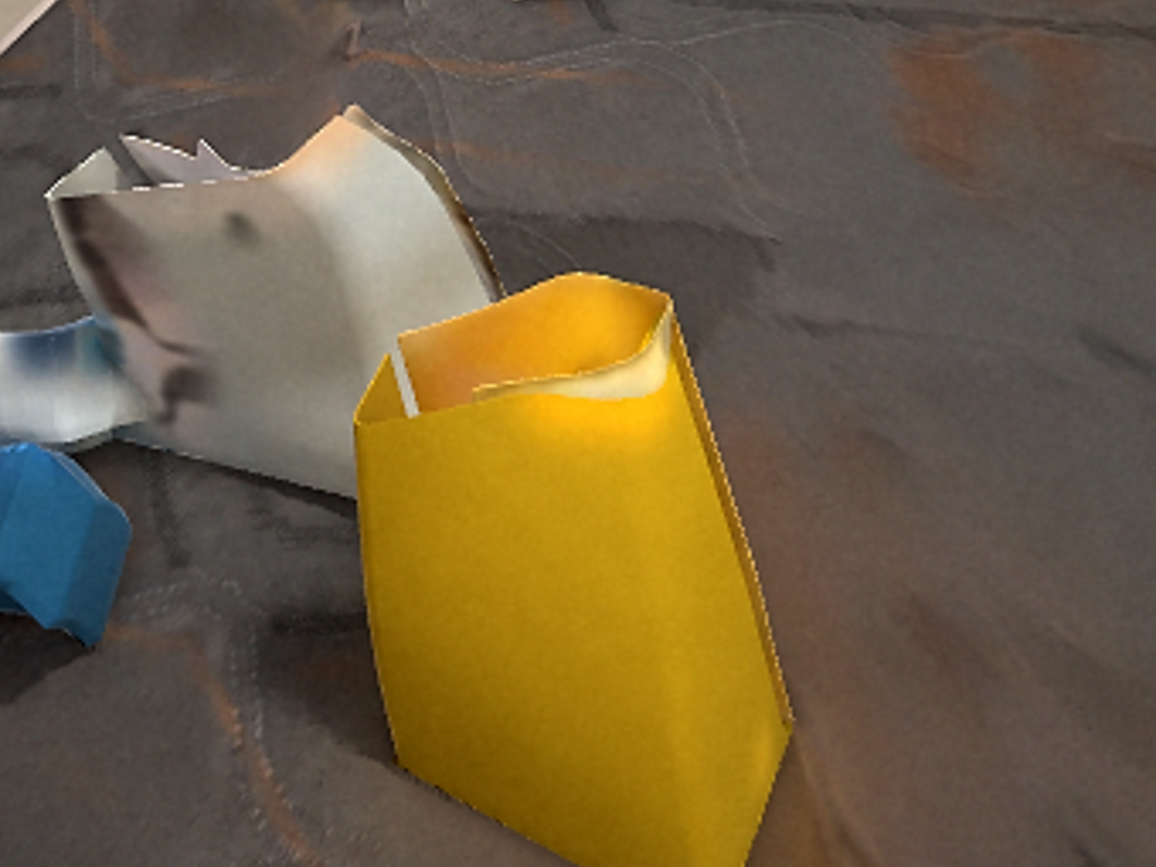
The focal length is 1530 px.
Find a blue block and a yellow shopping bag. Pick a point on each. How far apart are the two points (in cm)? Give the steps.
Blue block: at (18, 504), depth ≈ 111.2 cm
Yellow shopping bag: at (562, 545), depth ≈ 103.8 cm
Gap across the image ≈ 39.1 cm
Depth gap = 111.2 - 103.8 = 7.4 cm
Total distance = √(gap across the image² + depth gap²) = √(39.1² + 7.4²) = 39.8 cm
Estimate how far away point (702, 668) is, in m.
1.062
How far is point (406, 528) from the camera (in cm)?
103.4
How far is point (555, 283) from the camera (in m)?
1.086
